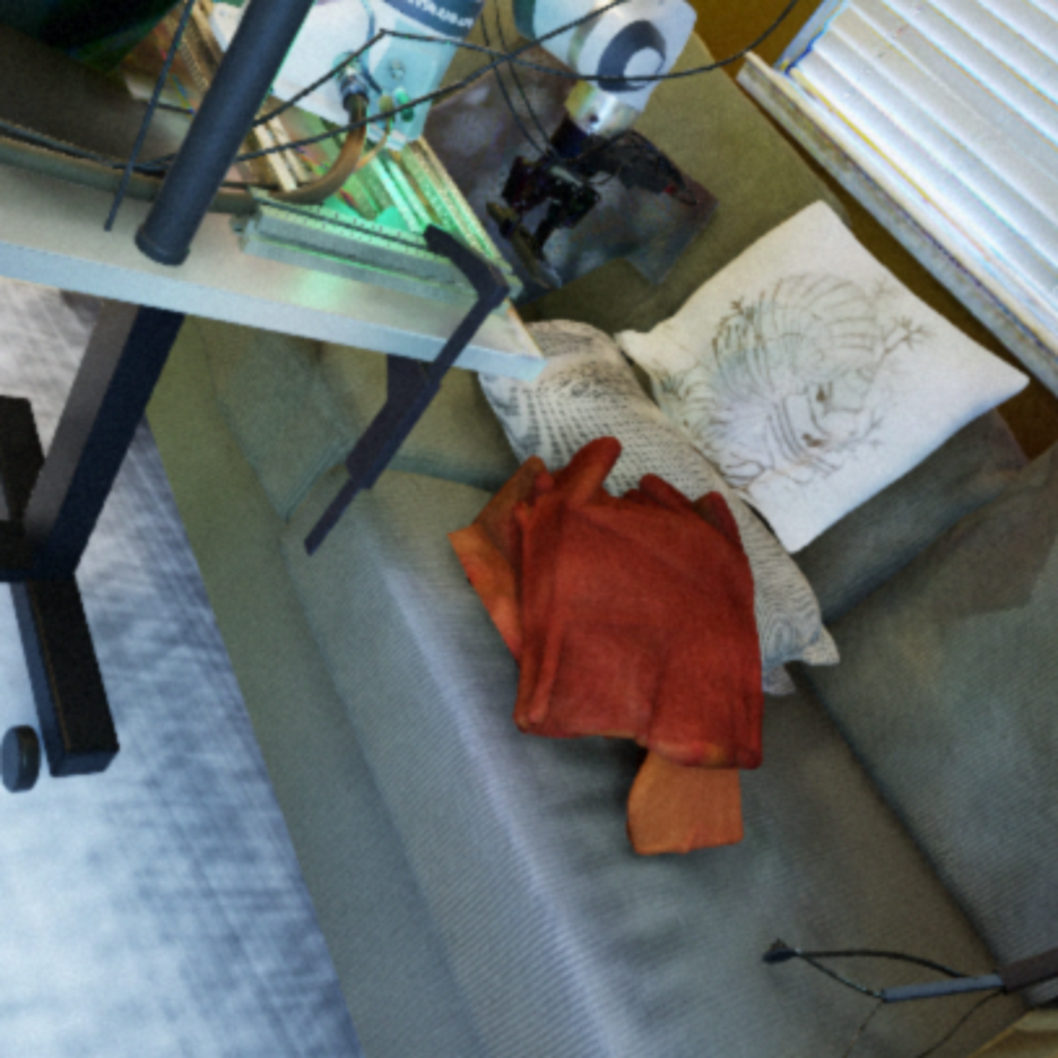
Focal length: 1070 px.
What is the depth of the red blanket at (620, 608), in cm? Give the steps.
Actual size ≈ 41.9 cm
Opposite edges: (568, 462), (705, 847)
Apparent size = √((705 - 568)² + (847 - 462)²) = 409 px
Depth = focal length × actual size / apparent size = 1070 × 41.9 / 409 = 109.6 cm
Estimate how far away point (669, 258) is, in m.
1.724
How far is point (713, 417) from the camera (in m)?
1.484
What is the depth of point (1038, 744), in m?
1.256
